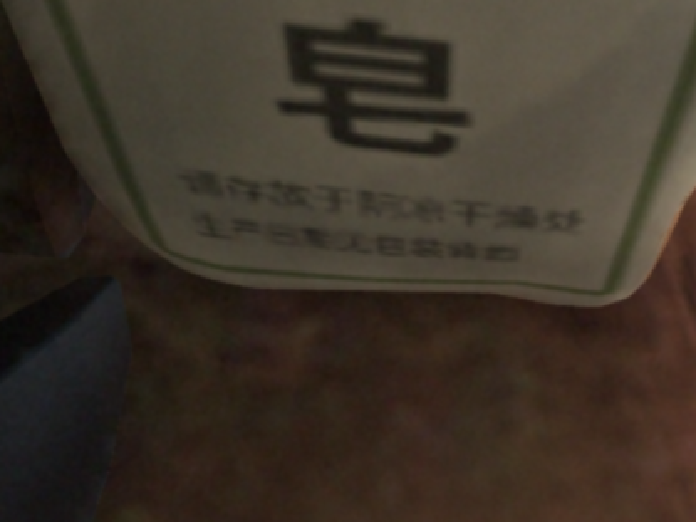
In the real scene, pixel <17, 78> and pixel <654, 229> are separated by 73 mm, point to point.
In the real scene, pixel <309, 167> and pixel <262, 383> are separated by 36 mm, point to point.
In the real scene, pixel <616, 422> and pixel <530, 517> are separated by 17 mm, point to point.
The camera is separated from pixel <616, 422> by 121 mm.
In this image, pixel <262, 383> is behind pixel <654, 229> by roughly 22 mm.
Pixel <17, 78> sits 112 mm from the camera.
